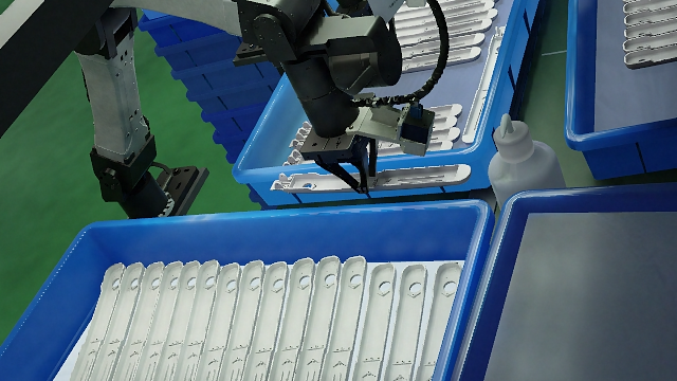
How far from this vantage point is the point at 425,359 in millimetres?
859

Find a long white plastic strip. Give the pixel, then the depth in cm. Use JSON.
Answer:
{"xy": [432, 174], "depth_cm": 105.2}

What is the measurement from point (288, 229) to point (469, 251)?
0.249m

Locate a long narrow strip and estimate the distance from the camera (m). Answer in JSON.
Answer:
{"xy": [287, 345], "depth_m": 0.950}

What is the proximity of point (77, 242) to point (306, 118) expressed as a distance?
1.427 feet

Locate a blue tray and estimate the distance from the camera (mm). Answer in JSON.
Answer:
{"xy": [620, 158], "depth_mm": 1036}

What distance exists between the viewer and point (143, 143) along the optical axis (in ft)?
4.008

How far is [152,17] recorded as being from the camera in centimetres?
196.0

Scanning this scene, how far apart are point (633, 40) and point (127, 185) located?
71.5cm

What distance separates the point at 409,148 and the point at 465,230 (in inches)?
5.03

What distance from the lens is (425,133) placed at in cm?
97.4

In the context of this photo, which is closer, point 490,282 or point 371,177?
point 490,282

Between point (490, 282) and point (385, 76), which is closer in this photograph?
point (490, 282)

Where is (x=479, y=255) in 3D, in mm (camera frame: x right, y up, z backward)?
(133, -61, -842)

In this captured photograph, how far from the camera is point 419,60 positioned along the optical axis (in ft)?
4.598

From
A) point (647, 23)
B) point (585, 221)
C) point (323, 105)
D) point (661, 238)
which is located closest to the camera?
point (661, 238)

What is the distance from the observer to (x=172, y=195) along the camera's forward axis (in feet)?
4.379

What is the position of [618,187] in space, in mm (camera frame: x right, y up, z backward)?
(263, 2, -843)

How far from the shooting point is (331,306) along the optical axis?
3.169 ft

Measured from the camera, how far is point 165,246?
112.3 centimetres
